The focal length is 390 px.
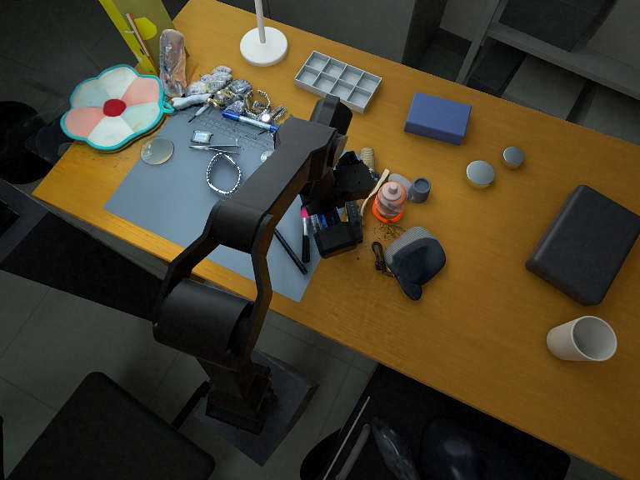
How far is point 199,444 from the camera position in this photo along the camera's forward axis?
1448 mm

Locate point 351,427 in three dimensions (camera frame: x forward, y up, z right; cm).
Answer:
(74.2, -35.2, 5.9)

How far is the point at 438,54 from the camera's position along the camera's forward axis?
2045 mm

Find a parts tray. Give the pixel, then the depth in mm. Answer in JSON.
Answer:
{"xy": [326, 71], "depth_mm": 888}

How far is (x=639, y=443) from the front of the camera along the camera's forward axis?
627 millimetres

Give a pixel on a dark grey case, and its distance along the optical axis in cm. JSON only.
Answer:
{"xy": [597, 221], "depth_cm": 70.8}

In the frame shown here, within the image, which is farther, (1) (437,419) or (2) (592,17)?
(2) (592,17)

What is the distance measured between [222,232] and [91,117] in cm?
70.6

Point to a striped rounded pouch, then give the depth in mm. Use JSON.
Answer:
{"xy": [426, 252], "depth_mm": 696}

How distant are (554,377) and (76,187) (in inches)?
37.97

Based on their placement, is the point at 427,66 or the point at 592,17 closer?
the point at 592,17

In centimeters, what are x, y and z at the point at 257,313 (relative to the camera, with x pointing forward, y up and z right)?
(31.1, -5.8, -5.0)

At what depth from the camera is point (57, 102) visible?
6.520 ft

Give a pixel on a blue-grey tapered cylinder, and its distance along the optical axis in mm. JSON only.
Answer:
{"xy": [424, 187], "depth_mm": 751}

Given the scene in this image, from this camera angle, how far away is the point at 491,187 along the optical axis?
785 mm

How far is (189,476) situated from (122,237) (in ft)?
2.294

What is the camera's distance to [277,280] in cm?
72.8

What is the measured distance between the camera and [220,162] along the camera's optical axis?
81.6 centimetres

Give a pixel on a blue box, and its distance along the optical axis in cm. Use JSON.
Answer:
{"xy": [436, 126], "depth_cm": 79.4}

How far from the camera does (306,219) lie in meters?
0.757

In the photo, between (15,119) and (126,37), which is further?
(15,119)

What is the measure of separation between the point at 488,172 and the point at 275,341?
1.084 m

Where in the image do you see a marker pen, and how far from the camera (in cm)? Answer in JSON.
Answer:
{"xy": [239, 118], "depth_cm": 83.3}
